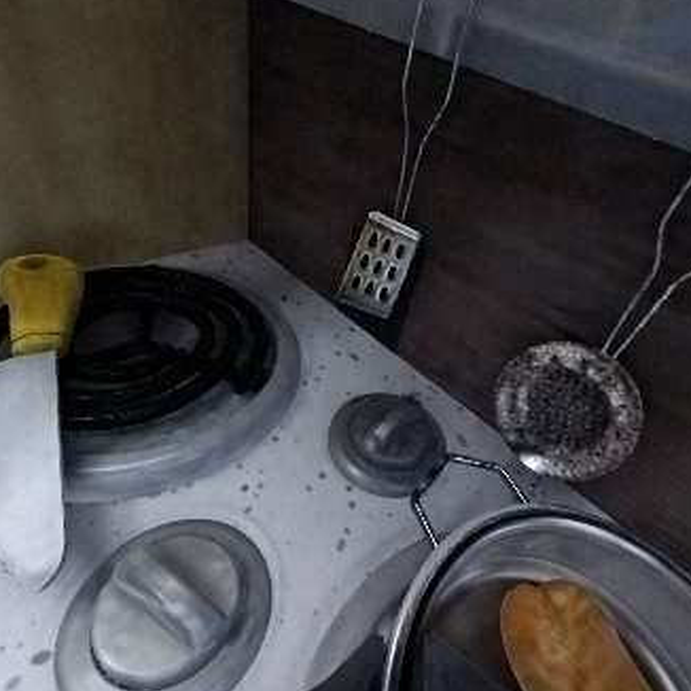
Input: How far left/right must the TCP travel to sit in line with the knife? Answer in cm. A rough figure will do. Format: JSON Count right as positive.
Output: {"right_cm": -12}
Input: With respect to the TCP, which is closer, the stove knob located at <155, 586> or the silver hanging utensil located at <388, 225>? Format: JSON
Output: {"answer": "stove knob"}
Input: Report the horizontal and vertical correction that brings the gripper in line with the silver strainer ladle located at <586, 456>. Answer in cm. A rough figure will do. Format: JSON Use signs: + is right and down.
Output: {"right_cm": 7, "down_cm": -1}
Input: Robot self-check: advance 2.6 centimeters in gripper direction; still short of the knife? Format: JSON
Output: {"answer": true}
